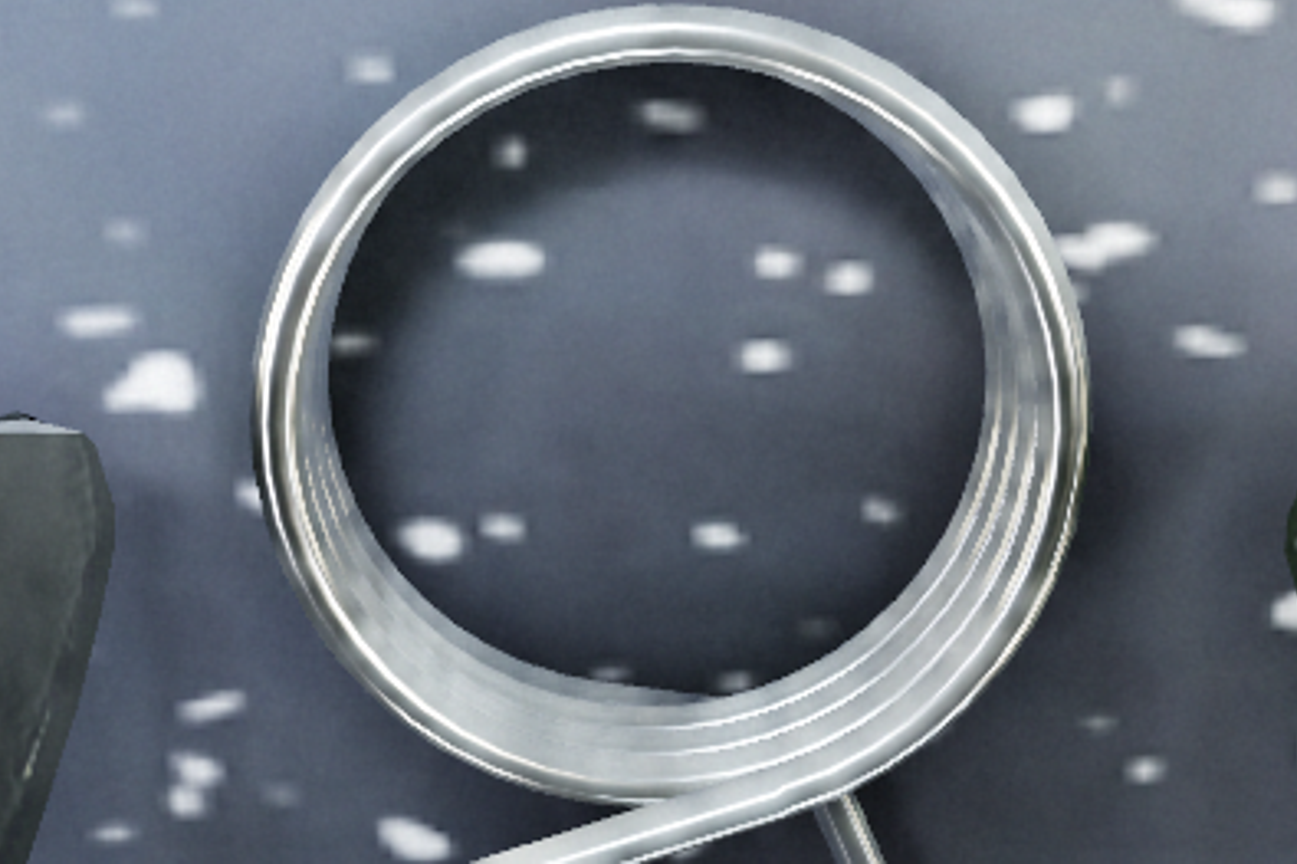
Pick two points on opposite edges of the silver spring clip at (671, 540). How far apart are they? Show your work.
Physical size ≈ 5.9 cm
Endpoints: (671, 3), (671, 854)
Apparent size = 854 - 3 = 851 px
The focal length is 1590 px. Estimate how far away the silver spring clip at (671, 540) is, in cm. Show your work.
Distance from the camera = focal length * physical size / apparent size = 1590 * 5.9 / 851 = 11.0 cm
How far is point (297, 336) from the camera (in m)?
0.108
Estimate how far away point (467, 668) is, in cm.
12.4
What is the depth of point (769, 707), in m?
0.125
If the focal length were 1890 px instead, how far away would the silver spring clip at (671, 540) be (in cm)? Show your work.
Distance from the camera = focal length * physical size / apparent size = 1890 * 5.9 / 851 = 13.1 cm
